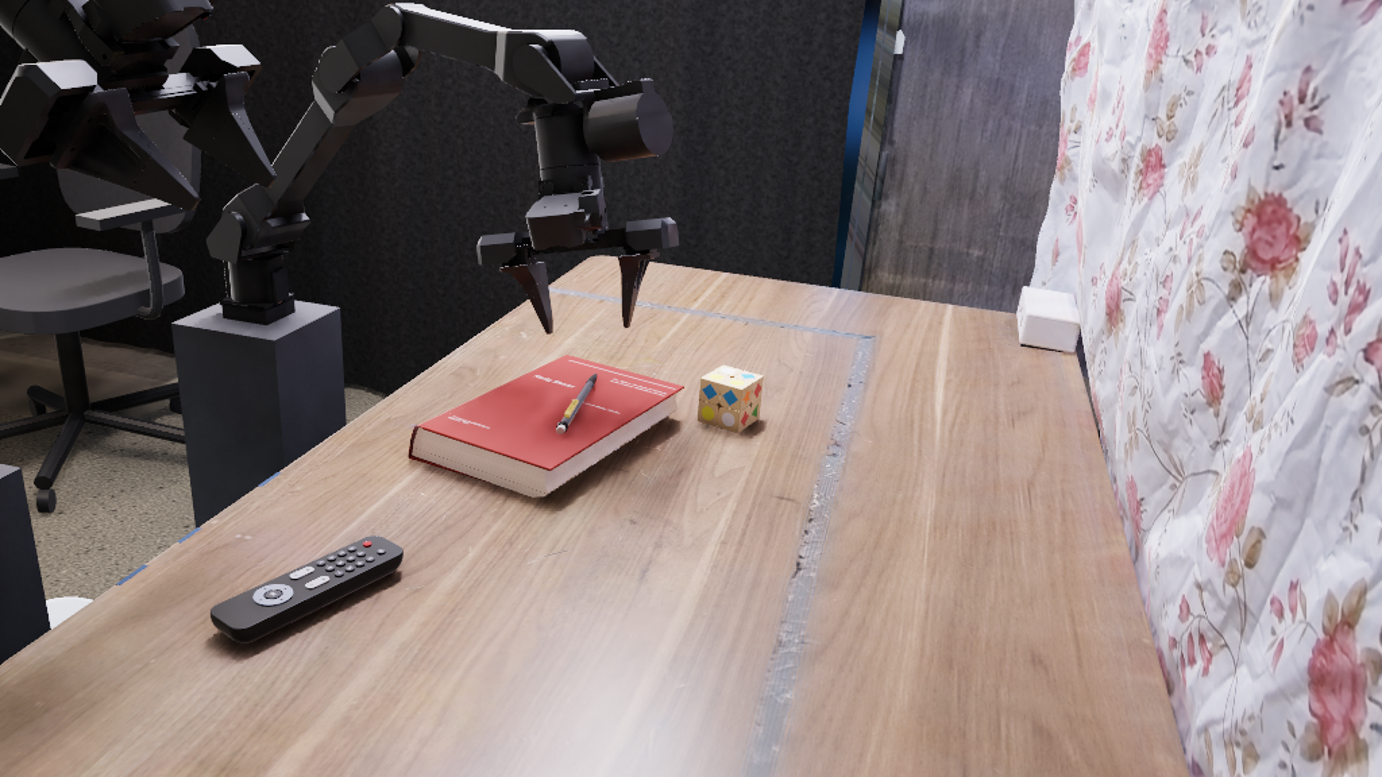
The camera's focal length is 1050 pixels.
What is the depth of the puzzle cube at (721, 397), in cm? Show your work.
Real span ≈ 6.8 cm
Opposite edges: (699, 395), (761, 403)
Span in the image = √((761 - 699)² + (403 - 395)²) = 63 px
Depth = focal length × real span / span in the image = 1050 × 6.8 / 63 = 113.3 cm
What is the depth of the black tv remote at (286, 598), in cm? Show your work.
Real span ≈ 14.0 cm
Opposite edges: (219, 629), (400, 547)
Span in the image = √((400 - 219)² + (629 - 547)²) = 199 px
Depth = focal length × real span / span in the image = 1050 × 14.0 / 199 = 73.9 cm
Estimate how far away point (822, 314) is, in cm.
147.3
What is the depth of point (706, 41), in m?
2.61
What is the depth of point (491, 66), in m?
0.99
